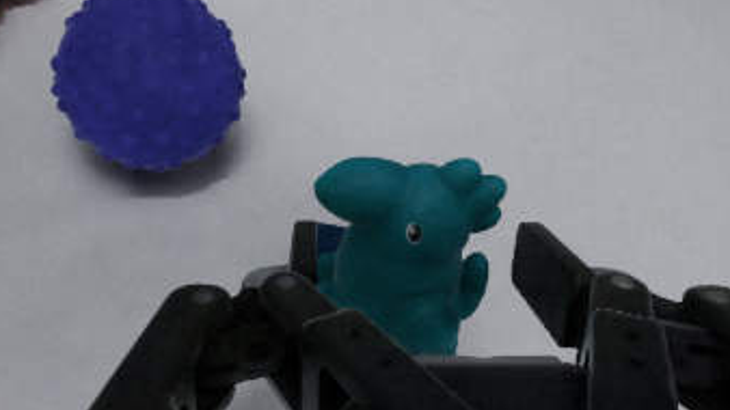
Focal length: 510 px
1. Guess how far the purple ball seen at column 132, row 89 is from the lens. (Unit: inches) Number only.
7.7
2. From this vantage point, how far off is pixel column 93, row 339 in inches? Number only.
8.0
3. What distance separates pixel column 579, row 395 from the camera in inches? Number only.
3.6
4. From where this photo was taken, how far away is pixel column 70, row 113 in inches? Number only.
8.2
